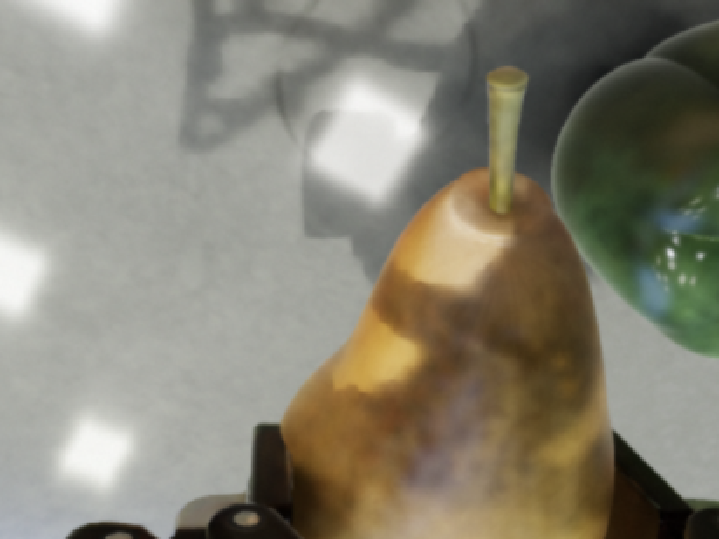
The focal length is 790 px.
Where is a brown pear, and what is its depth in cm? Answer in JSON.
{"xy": [438, 419], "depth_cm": 11.2}
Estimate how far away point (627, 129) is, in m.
0.19
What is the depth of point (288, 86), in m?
0.24
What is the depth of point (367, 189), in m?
0.26
